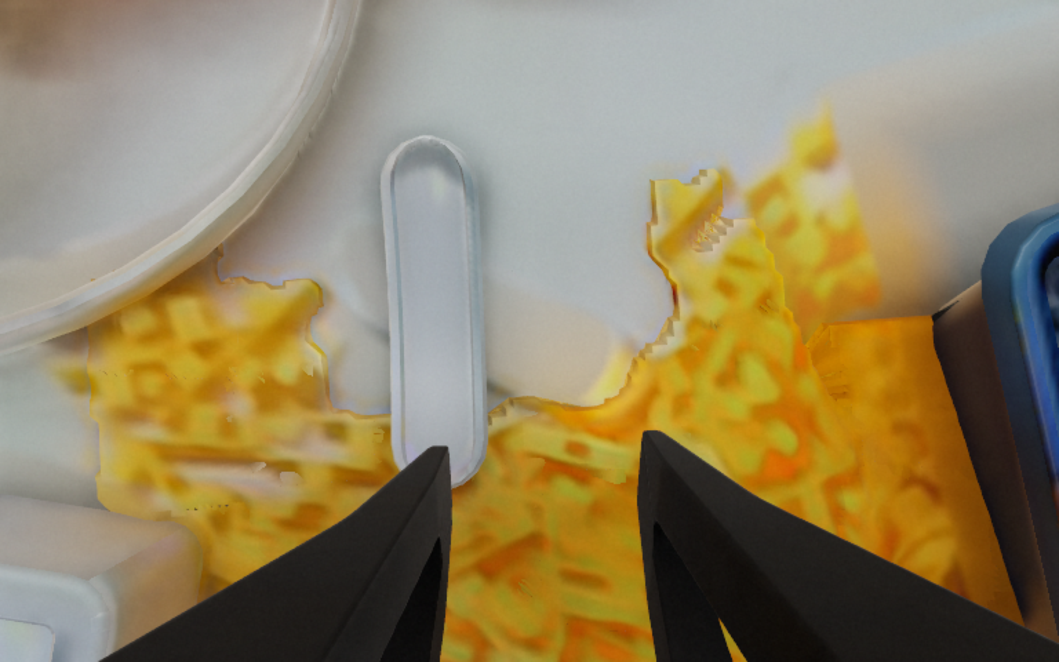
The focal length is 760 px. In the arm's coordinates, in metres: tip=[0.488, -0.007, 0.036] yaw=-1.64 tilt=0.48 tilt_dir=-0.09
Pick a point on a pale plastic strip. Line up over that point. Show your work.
Pale plastic strip: pixel (450, 333)
Going straight down, the gripper lands at: (538, 437)
Error right in the image ≈ -0.019 m
Error up in the image ≈ 0.023 m
Image right, in the arm's axes = (cos(yaw), sin(yaw)) = (cos(-1.64), sin(-1.64)) = (-0.069, -0.998)
Image up, in the arm's axes = (-sin(yaw), cos(yaw)) = (0.998, -0.069)
Move = error right × image right + error up × image up = -0.019 × (-0.069, -0.998) + 0.023 × (0.998, -0.069) = (0.024, 0.017) m
Goal = tip + move = (0.488, -0.007) + (0.024, 0.017) = (0.512, 0.010) m
Distance to move = √(0.024² + 0.017²) = 0.029 m
Lined up before the move (within 0.02 m)? 0.029 ≥ 0.02, so no
